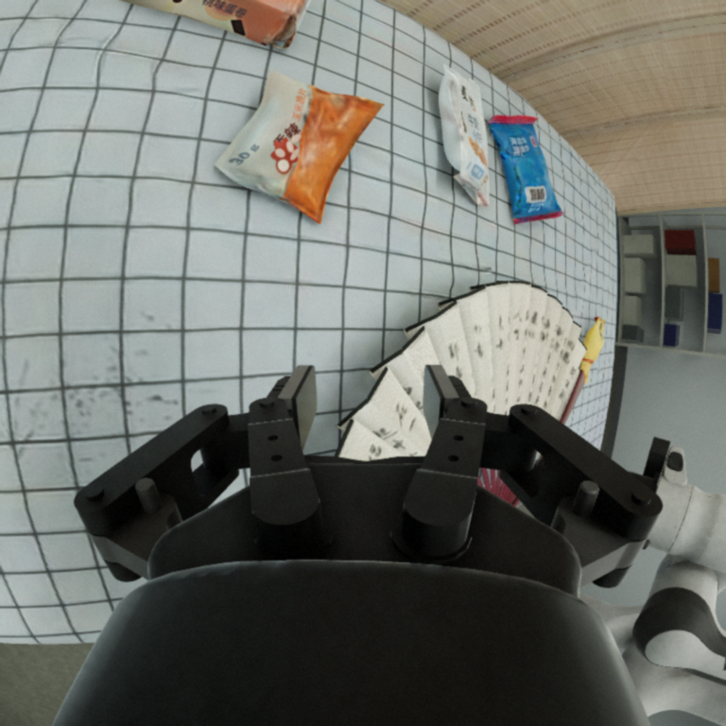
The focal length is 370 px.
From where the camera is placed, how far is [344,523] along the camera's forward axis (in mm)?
66

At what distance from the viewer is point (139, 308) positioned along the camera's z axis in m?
0.227

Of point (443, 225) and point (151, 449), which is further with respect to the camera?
point (443, 225)

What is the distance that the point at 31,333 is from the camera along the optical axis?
0.181 metres

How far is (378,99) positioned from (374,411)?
31.3cm

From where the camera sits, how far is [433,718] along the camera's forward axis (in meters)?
0.014

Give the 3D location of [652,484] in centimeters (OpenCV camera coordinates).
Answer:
(34.6, 14.5, 32.9)

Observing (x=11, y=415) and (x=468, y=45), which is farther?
(x=468, y=45)

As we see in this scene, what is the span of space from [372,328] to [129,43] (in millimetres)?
345

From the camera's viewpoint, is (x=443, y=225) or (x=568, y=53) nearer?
(x=443, y=225)

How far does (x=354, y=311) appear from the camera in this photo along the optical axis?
0.335m

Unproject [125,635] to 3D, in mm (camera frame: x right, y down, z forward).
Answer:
(-21, 24, 21)

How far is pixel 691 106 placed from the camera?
533mm

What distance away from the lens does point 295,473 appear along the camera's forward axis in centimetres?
6.8

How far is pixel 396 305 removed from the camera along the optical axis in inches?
14.28

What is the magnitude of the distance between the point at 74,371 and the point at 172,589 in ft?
0.841

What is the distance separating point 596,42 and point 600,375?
2.445 feet
